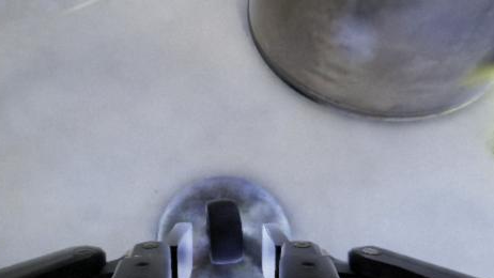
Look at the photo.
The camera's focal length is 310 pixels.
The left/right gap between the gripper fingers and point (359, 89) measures eight centimetres to the right.
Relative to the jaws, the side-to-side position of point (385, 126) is ten centimetres to the right.
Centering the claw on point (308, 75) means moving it five centimetres to the right and nine centimetres up.
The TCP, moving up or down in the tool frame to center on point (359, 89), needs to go eight centimetres up.
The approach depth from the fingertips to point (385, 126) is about seven centimetres.
